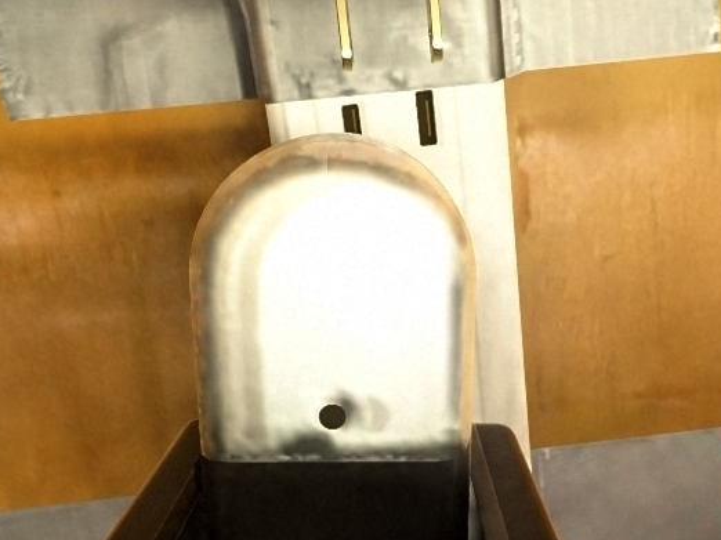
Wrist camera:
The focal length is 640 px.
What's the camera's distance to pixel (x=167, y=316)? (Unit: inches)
~6 in
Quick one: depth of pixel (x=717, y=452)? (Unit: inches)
~6 in
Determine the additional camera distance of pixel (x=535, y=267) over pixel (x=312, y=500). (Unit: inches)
~4 in
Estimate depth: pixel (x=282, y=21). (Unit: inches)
~4 in
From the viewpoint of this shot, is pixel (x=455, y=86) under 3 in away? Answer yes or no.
no
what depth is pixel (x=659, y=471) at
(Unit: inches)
~6 in
